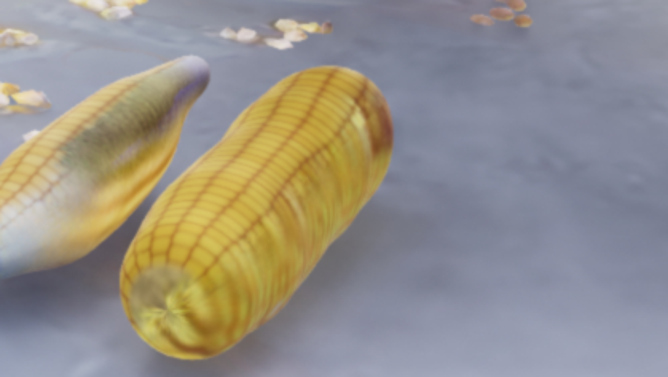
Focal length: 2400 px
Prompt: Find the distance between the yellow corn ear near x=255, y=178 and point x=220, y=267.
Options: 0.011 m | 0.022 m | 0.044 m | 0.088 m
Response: 0.044 m

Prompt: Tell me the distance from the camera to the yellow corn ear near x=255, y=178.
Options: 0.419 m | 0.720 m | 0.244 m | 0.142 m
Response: 0.720 m

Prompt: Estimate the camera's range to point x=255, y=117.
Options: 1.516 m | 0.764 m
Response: 0.764 m

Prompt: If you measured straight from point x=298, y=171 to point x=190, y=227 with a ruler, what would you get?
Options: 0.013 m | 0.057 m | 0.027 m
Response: 0.057 m

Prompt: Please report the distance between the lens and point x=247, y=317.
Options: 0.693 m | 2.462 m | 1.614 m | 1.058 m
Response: 0.693 m

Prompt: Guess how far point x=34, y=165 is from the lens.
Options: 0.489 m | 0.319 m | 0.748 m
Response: 0.748 m

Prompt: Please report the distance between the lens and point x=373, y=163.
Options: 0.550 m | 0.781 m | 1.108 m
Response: 0.781 m

